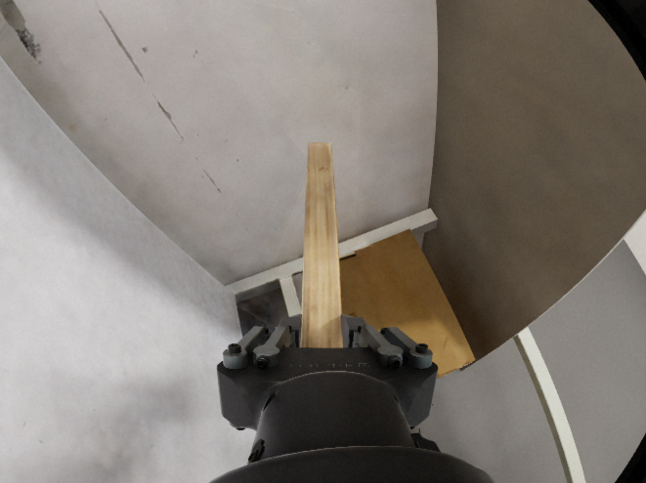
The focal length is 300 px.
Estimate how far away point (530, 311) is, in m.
0.469
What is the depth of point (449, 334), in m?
0.639
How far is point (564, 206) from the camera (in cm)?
31.0
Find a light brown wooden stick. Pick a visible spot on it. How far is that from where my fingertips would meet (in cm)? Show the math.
Where the fingertips would meet: pixel (321, 317), depth ≈ 22.9 cm
Light brown wooden stick: pixel (324, 298), depth ≈ 23.9 cm
Forward = object depth - fingertip depth = 23.9 - 22.9 = 1.0 cm
Right of the fingertips ≈ 0.3 cm
Down from the fingertips ≈ -1.4 cm
Distance = √(forward² + right² + down²) = √(1.0² + 0.3² + (-1.4)²) = 1.7 cm
